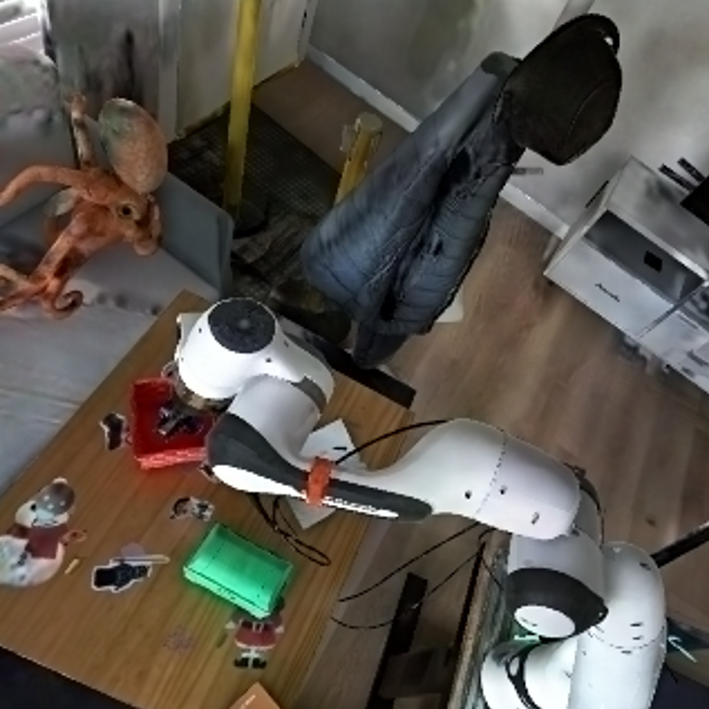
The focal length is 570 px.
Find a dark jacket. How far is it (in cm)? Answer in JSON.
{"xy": [401, 280], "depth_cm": 136.5}
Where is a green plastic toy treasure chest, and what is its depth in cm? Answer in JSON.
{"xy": [240, 582], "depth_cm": 77.7}
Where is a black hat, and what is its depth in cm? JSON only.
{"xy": [566, 63], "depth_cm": 92.8}
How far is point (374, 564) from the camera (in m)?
1.888
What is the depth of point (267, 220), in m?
2.408
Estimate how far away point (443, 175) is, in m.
1.149
